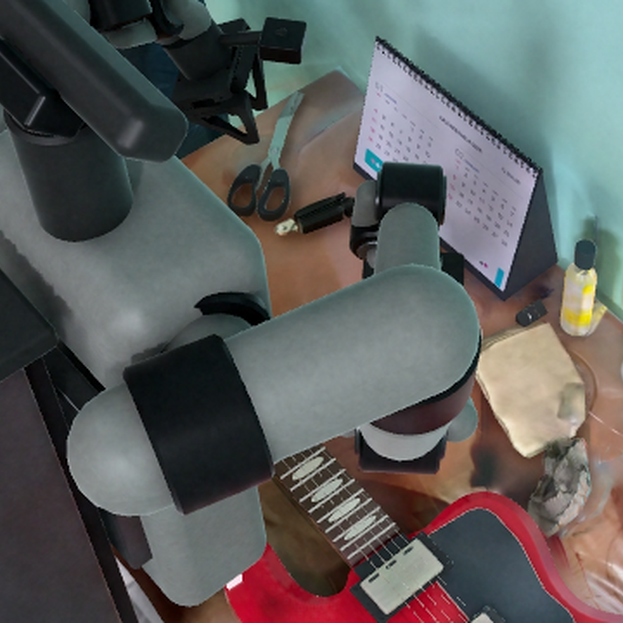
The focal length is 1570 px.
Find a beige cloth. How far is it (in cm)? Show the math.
Pixel: (516, 359)
Edges: (489, 405), (574, 365)
Size in pixels = sqrt((574 - 489)^2 + (405 - 365)^2) = 94 px
True size: about 10.3 cm
Depth = focal length * true size / size in pixels = 1570 * 10.3 / 94 = 172.0 cm
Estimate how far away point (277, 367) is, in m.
0.920
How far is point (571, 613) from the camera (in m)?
1.436
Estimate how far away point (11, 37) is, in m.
0.876
